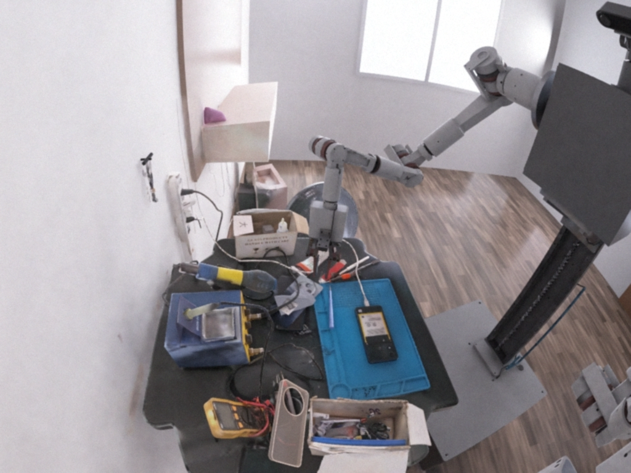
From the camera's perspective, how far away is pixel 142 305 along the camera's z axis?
27.19 inches

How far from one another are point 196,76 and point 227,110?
1.034 feet

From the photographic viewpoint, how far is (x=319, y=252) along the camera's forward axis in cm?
94.0

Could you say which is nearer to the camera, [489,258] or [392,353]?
[392,353]

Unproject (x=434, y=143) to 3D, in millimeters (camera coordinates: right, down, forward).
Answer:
(347, -270, 833)

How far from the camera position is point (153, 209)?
2.535 feet

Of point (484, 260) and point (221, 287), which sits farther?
point (484, 260)

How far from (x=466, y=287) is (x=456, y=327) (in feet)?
2.77

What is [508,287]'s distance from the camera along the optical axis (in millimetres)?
1918

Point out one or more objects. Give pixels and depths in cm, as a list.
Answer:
- blue silicone mat (347, 368): 67.0 cm
- open black phone (368, 326): 75.7 cm
- clear phone case (281, 446): 48.2 cm

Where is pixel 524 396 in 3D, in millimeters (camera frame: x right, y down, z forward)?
(811, 622, 907)

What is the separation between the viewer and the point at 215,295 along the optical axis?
677mm

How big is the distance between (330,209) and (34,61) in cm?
64.5

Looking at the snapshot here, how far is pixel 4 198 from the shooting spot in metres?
0.25

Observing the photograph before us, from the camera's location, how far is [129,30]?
495 millimetres

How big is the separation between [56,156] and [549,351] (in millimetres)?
2360

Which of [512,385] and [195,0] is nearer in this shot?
[195,0]

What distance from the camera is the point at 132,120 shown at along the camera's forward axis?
0.60m
